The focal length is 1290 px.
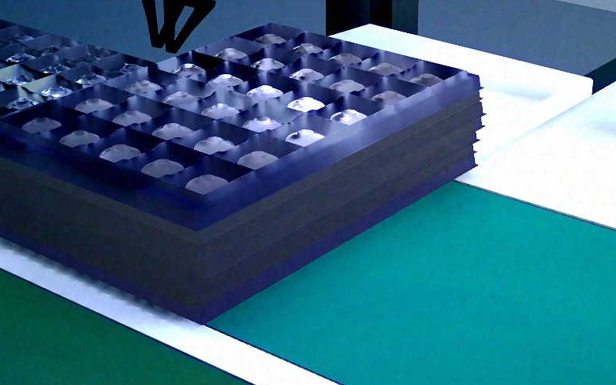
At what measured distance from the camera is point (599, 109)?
5.244ft

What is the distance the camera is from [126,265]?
1135mm

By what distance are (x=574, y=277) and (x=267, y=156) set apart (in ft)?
0.996

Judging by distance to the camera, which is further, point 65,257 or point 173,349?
point 65,257

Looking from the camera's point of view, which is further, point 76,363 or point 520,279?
point 520,279

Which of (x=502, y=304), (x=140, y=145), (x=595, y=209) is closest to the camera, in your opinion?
(x=502, y=304)

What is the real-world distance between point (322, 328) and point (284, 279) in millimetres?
94

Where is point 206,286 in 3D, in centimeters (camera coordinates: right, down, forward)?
(-8.7, 8.1, 110.4)

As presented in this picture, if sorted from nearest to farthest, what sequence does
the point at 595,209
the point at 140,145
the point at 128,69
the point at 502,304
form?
the point at 502,304 → the point at 140,145 → the point at 595,209 → the point at 128,69

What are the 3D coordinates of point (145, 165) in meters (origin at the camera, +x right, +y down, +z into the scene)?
(-0.147, -0.025, 1.170)

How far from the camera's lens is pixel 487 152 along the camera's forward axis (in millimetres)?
1471

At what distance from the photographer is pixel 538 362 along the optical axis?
1.049 m

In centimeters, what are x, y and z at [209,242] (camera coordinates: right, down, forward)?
(-8.3, 4.2, 108.6)

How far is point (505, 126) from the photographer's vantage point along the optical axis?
1.488 meters

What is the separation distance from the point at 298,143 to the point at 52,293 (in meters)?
0.264

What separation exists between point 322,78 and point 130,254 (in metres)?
0.325

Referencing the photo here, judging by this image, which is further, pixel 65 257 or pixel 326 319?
pixel 65 257

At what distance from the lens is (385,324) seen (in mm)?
1106

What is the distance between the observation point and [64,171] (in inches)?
45.67

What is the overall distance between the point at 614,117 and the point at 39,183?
0.734 m

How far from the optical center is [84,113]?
1253 millimetres

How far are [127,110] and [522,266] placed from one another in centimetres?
42.0

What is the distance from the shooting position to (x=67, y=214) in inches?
46.63
